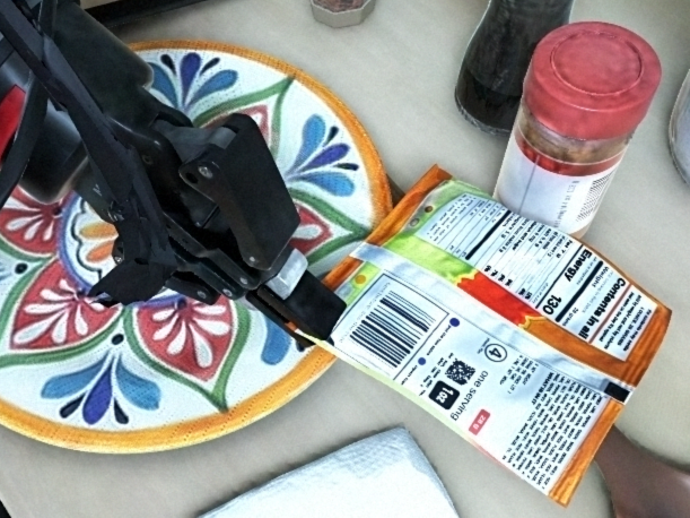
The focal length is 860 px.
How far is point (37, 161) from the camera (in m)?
0.330
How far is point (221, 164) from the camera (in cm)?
30.7
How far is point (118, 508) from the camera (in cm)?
40.5
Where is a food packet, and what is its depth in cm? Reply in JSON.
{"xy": [535, 343], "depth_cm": 36.6}
